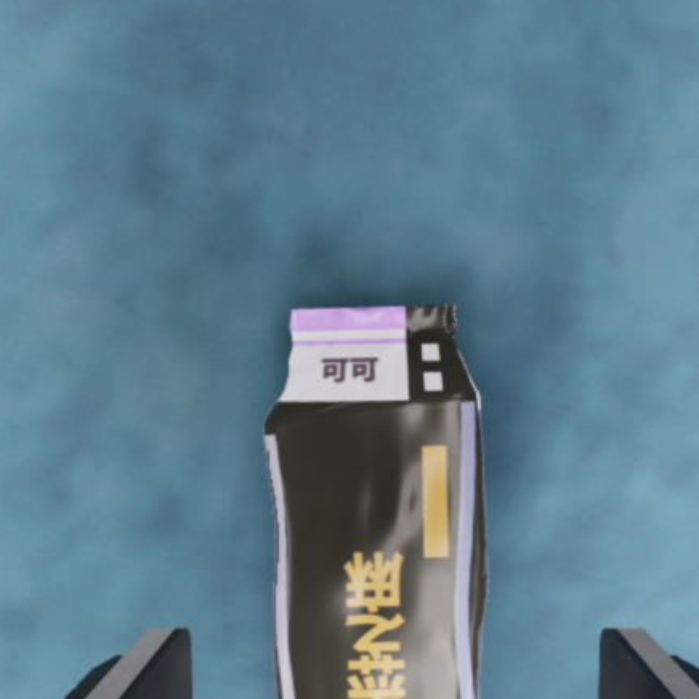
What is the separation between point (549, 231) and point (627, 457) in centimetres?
7.0

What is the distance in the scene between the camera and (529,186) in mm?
178

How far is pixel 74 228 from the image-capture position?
186 millimetres

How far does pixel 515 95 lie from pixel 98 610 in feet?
0.637

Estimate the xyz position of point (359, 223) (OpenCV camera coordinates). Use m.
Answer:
(0.003, -0.036, 0.181)

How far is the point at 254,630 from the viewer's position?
0.180 metres

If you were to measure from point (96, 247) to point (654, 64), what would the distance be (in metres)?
0.168

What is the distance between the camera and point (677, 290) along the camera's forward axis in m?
0.174

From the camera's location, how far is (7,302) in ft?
0.614

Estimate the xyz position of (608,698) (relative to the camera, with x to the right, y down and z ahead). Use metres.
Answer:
(0.048, 0.065, 0.106)

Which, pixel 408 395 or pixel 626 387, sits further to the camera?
pixel 626 387

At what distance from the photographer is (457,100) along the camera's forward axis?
0.180 metres

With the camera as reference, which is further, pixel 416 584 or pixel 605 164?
pixel 605 164

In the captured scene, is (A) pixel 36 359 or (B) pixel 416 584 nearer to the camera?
(B) pixel 416 584

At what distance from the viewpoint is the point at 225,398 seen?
182mm

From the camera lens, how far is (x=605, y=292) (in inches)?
6.90

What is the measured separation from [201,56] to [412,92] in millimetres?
61
